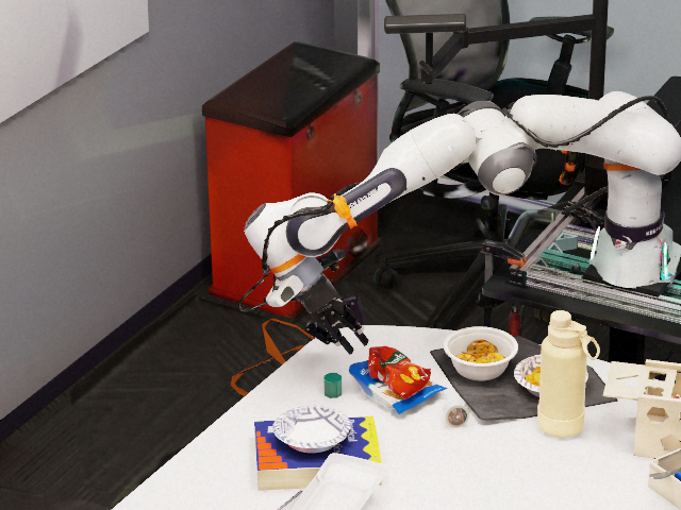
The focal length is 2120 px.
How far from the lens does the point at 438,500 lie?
4.07m

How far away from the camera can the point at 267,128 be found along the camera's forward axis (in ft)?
19.19

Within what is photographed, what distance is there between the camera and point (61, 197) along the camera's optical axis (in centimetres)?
556.3

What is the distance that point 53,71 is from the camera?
5.37 m

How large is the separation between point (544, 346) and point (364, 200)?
458 mm

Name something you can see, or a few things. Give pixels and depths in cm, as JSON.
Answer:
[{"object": "green octagonal prism", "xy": [330, 389], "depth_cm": 437.6}, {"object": "red snack bag", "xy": [384, 368], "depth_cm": 436.5}, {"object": "blue snack bag", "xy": [377, 389], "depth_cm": 435.6}, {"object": "tan water bottle", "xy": [560, 361], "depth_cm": 416.0}, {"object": "patterned bowl", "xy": [317, 437], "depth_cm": 417.8}]

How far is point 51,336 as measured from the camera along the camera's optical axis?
5.67 meters

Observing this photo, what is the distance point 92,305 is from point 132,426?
15.39 inches

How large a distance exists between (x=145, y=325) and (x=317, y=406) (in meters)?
1.94

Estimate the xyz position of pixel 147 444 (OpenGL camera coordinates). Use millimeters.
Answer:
(-506, -497, -5553)

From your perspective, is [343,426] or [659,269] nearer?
[343,426]

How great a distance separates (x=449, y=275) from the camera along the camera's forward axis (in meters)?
6.32

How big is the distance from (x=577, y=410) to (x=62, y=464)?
174.2 cm

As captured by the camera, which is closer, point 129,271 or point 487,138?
point 487,138

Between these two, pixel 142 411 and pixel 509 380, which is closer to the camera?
pixel 509 380

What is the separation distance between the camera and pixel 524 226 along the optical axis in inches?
189.24

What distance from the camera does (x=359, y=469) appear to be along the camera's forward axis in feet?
13.37

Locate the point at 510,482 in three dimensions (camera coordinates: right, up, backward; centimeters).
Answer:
(33.0, -44.3, -412.0)
